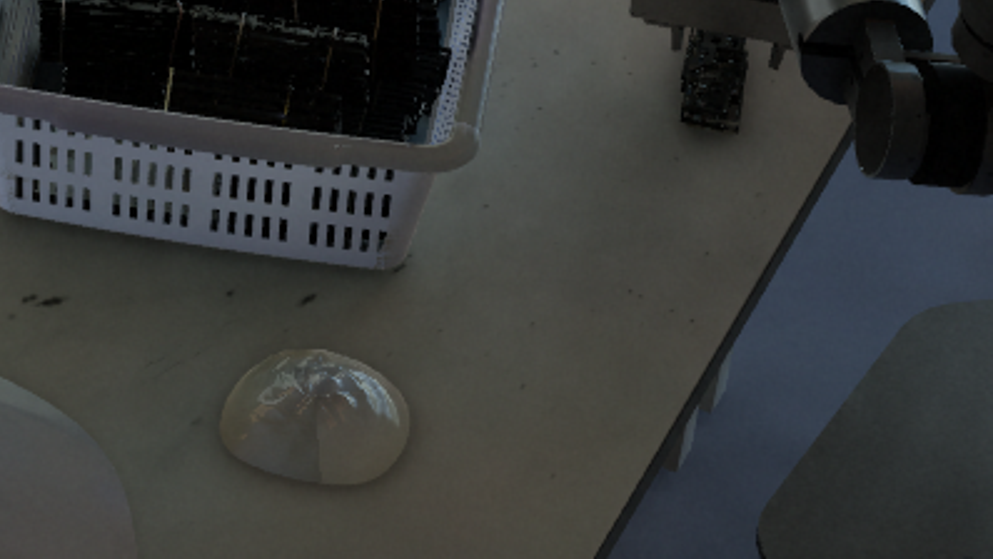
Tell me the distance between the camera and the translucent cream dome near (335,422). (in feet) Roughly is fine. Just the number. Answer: 9
